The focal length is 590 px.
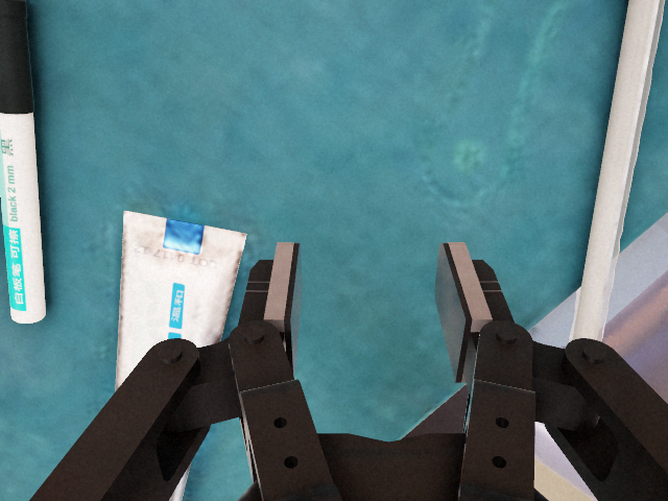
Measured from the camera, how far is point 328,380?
31.2cm

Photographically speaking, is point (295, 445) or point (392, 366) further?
point (392, 366)

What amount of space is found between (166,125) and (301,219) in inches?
2.88

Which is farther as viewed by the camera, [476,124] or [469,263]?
[476,124]

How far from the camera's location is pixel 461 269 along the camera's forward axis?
6.36 inches

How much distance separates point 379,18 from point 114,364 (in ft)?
0.71

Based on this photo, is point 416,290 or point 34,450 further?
point 34,450

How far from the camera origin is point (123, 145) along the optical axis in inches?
10.45

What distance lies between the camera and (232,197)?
27.4cm

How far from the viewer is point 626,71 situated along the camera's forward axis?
0.24m

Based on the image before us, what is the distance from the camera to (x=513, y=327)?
141 millimetres

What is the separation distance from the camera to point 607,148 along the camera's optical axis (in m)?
0.25

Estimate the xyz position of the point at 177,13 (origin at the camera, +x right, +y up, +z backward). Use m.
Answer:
(-0.064, 0.098, -0.243)

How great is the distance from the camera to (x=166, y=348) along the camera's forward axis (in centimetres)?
13.3

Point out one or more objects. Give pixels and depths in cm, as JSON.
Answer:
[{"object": "long thin strip", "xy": [606, 247], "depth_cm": 26.7}, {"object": "white marker", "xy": [29, 239], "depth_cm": 27.0}]

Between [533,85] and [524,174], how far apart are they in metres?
0.04

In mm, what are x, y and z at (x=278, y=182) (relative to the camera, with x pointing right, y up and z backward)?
(-26, 31, -270)

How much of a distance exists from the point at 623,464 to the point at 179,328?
0.700 feet
